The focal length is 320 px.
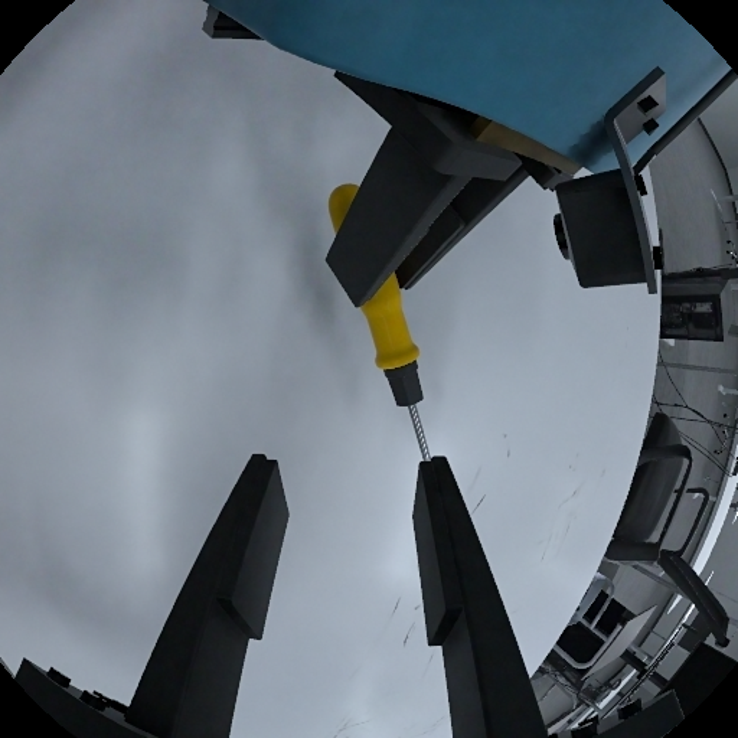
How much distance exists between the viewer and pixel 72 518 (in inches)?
5.32

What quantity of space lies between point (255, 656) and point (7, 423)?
0.841 ft

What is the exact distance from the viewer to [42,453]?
127mm

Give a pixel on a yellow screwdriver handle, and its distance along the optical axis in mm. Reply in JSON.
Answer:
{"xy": [388, 303], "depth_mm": 121}

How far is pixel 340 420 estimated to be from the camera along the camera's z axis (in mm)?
185

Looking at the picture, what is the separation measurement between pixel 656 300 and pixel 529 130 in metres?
0.430

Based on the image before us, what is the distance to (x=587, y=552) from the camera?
294 mm

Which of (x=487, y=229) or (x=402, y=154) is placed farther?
(x=487, y=229)

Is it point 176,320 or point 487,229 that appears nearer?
point 176,320

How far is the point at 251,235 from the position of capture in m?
0.159

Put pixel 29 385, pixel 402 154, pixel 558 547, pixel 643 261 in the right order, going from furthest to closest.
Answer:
pixel 558 547 > pixel 29 385 > pixel 402 154 > pixel 643 261

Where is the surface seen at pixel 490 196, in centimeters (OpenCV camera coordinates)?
(3.8, -5.3, 8.6)

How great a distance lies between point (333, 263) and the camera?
11.5 centimetres

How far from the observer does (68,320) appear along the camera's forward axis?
13.0cm

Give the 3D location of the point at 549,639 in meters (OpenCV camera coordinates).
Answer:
(0.270, 0.404, 0.311)

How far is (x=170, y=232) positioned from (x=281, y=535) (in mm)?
162

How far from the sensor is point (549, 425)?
0.238 meters

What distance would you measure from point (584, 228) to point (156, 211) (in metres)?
0.196
